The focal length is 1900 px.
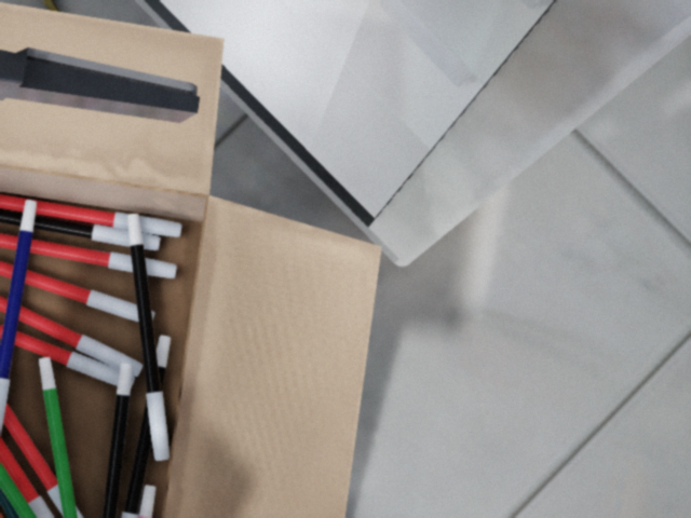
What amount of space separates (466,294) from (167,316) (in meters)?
0.552

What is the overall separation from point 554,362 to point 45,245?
2.098 feet

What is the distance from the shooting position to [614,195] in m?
1.663

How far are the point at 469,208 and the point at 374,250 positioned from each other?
152mm

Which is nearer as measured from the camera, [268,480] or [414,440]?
[268,480]

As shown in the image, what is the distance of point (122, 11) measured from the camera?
1643 mm

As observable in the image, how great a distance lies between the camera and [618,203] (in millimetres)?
1663

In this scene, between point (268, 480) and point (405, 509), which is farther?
point (405, 509)

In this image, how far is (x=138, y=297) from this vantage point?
43.98 inches

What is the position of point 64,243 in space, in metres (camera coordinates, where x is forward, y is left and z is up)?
(1.133, 0.168, 0.009)

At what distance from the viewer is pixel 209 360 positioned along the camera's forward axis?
1015 mm

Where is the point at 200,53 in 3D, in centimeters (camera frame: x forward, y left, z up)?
(104.7, 8.0, 11.3)

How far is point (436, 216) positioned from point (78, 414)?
279 millimetres

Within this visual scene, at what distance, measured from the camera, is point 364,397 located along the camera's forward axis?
5.342 feet

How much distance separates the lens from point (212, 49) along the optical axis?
1.049 m

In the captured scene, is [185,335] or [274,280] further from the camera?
[185,335]

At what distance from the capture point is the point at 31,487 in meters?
1.111
